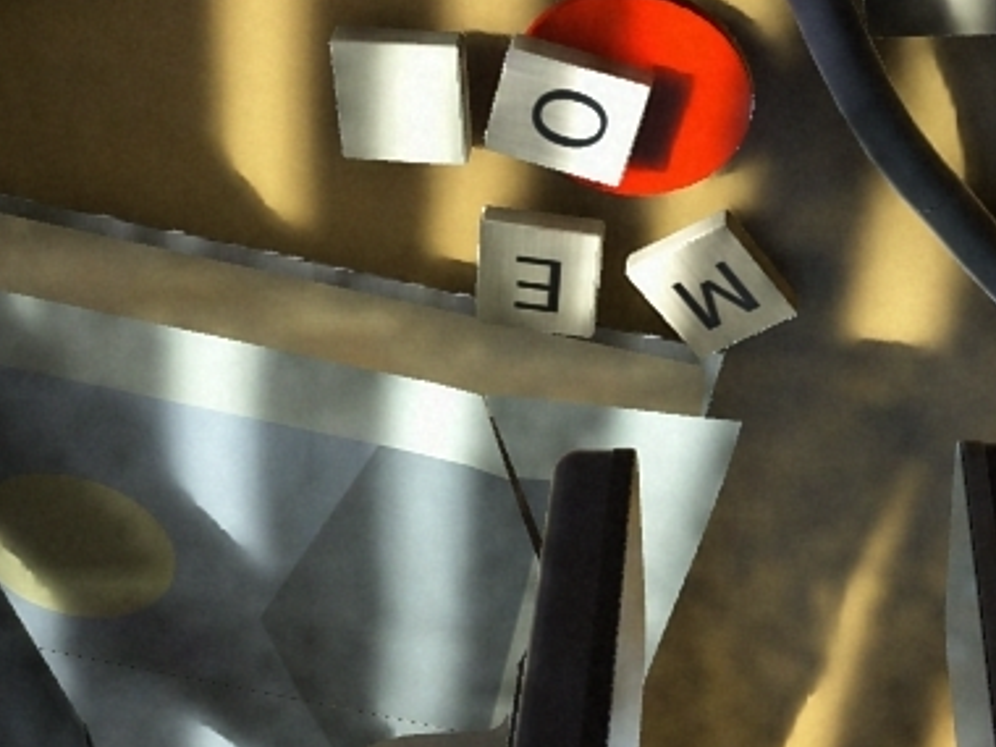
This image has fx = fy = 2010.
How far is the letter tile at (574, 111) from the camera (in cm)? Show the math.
Real size ≈ 2.0 cm
Edges: (498, 90), (636, 128)
Size in the image = √((636 - 498)² + (128 - 90)²) = 143 px
Distance from the camera = focal length · real size / size in the image = 2010 · 2.0 / 143 = 28.1 cm
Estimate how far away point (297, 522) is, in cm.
30.9
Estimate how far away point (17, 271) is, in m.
0.29
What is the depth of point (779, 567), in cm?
34.2
